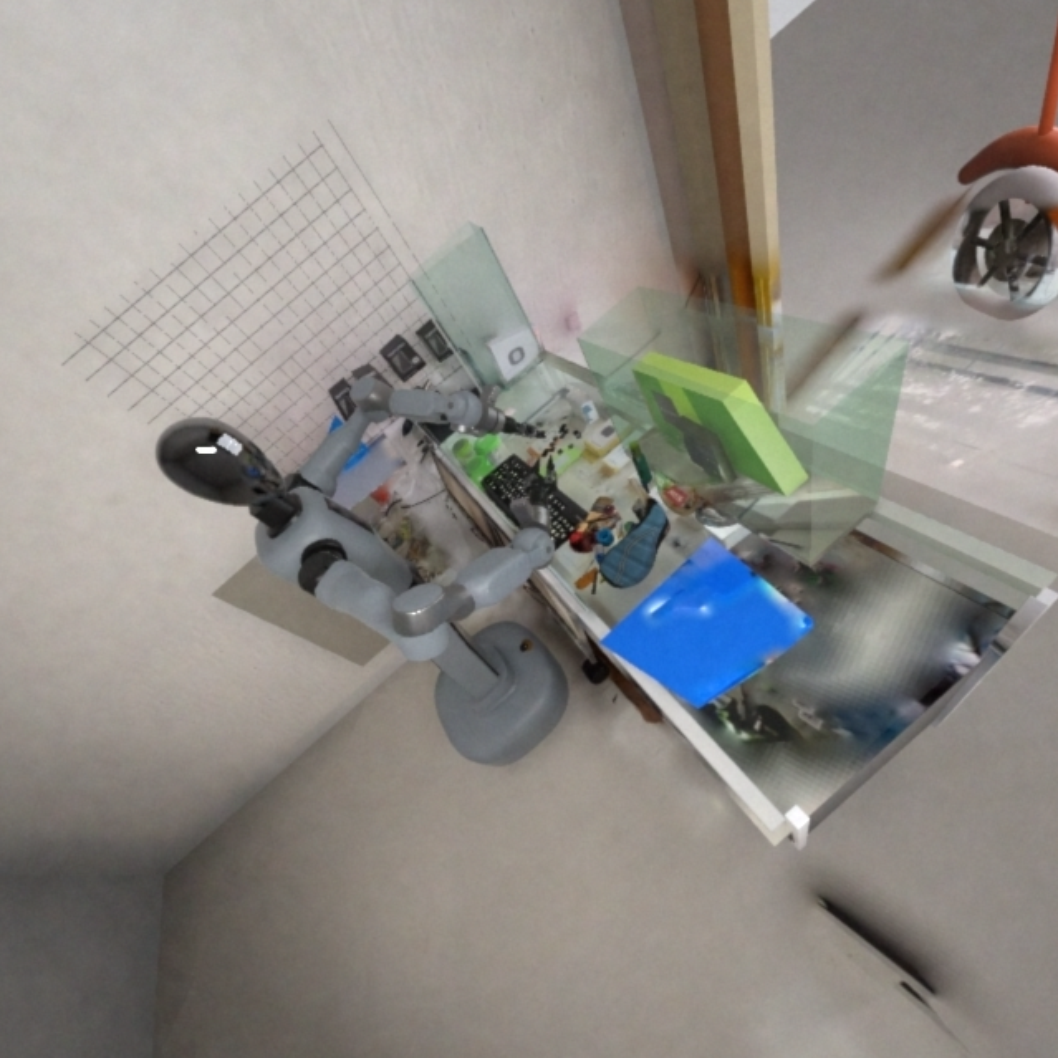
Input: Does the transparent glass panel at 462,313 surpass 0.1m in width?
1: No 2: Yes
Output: 2
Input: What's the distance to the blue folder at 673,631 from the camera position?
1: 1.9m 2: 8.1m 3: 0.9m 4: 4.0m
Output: 3
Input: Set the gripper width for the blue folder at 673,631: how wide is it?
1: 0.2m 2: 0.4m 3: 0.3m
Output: 3
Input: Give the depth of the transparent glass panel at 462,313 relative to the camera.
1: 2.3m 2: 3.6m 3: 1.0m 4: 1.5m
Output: 4
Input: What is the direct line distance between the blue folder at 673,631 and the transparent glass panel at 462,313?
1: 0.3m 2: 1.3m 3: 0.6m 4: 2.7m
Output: 2
